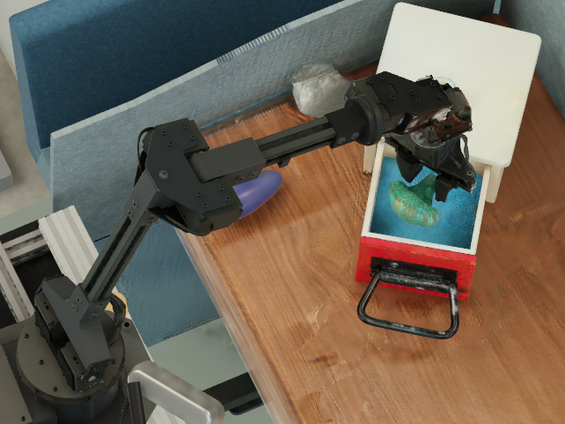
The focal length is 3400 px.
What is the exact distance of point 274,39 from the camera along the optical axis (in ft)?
10.919

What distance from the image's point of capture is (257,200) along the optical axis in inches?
131.82

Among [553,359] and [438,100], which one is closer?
[438,100]

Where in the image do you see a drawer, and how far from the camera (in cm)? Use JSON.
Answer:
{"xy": [428, 264], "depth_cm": 328.0}

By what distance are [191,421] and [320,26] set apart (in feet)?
1.973

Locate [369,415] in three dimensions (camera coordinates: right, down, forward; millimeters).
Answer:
(84, 196, 3278)

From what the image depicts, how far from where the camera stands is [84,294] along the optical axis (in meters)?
3.109

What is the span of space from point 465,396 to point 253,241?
0.263 metres

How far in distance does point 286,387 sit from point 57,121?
471 millimetres

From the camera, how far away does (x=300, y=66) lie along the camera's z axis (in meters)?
3.418

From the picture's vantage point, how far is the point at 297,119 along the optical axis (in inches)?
134.76

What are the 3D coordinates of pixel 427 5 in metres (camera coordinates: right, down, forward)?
(0.146, -0.208, 3.430)

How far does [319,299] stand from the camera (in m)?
3.333

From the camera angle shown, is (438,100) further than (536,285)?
No

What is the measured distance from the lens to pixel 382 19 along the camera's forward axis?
3.410 metres

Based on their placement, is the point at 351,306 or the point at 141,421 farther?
the point at 351,306

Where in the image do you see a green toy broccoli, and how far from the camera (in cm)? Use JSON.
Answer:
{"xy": [414, 200], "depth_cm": 324.8}

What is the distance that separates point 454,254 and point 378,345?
0.124m

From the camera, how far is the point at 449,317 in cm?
332.8
